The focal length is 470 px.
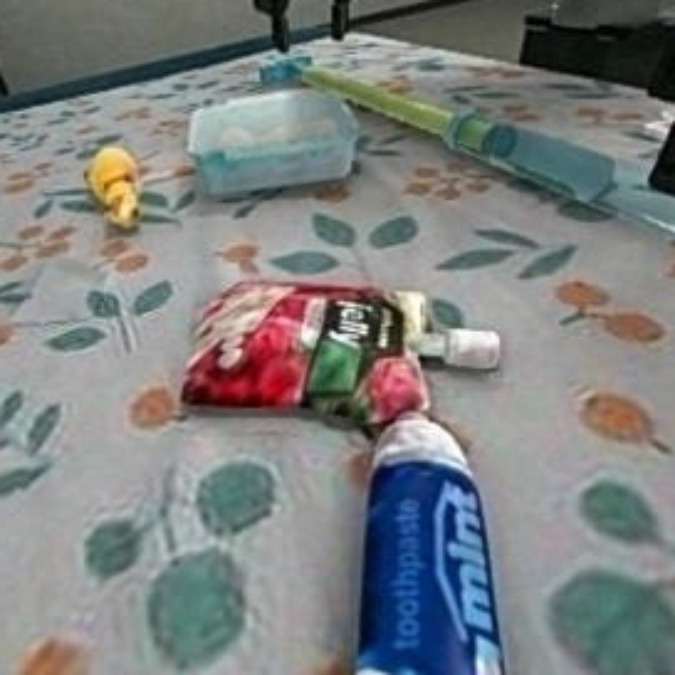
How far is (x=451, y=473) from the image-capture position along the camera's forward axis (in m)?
0.17

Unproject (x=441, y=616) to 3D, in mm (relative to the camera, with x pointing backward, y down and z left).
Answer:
(-137, 74, -21)

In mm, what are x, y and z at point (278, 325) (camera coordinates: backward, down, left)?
(-227, -6, 39)

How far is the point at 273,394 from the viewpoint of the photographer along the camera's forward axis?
21.0 cm

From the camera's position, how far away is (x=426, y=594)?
0.458 ft

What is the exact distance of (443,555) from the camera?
0.15m

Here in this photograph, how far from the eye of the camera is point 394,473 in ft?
0.54

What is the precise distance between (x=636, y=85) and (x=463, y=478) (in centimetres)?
77.8

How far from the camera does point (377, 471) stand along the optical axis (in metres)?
0.17

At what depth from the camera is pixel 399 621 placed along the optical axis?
0.14 metres

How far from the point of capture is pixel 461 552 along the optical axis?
5.87 inches
